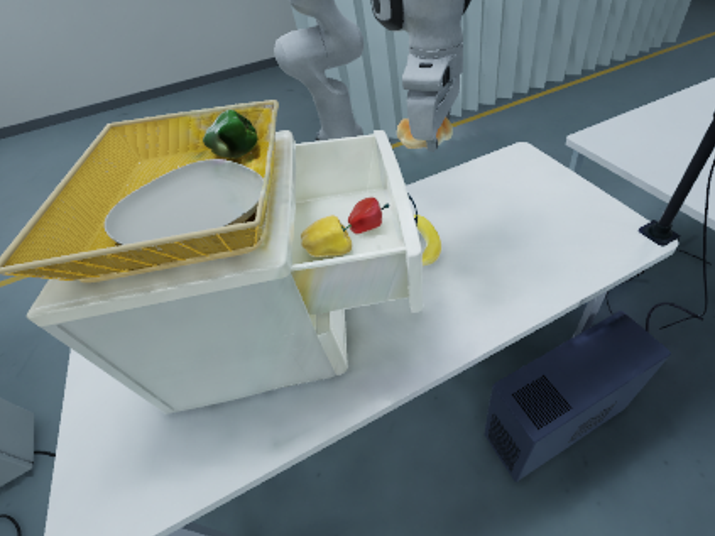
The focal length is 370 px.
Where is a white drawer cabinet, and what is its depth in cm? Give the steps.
Position in the image: (251, 350)
Edges: (115, 379), (407, 189)
Span in pixels = sqrt((407 - 115)^2 + (379 - 189)^2) = 348 px
Real span: about 58.4 cm
Distance = focal length * real span / span in pixels = 370 * 58.4 / 348 = 62.1 cm
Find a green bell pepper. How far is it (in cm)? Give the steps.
Position in the image: (227, 129)
Edges: (214, 153), (248, 120)
Span in pixels = sqrt((248 - 214)^2 + (153 - 120)^2) = 47 px
Real span: about 8.8 cm
Distance = focal length * real span / span in pixels = 370 * 8.8 / 47 = 69.3 cm
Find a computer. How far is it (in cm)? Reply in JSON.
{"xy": [582, 403], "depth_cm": 99.7}
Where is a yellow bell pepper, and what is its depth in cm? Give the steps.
Position in the image: (330, 244)
Edges: (301, 238), (347, 233)
Span in pixels = sqrt((347 - 301)^2 + (238 - 233)^2) = 46 px
Real span: about 9.0 cm
Distance = focal length * real span / span in pixels = 370 * 9.0 / 46 = 72.4 cm
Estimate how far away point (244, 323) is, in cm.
58.4
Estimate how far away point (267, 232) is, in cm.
56.7
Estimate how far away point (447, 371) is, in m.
0.741
